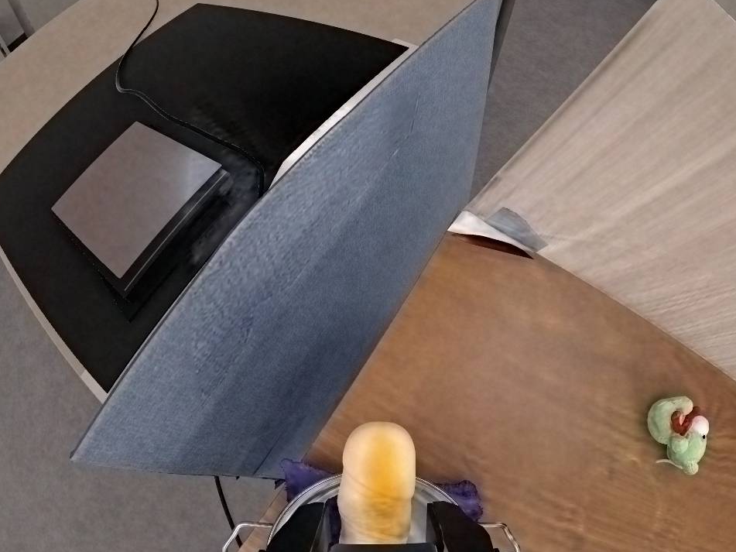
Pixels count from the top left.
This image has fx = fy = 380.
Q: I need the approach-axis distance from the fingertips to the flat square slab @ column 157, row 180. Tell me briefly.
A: Approximately 9.8 centimetres.
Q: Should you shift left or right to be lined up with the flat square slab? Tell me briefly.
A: Looks like left.
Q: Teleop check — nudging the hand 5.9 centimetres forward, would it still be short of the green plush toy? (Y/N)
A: N
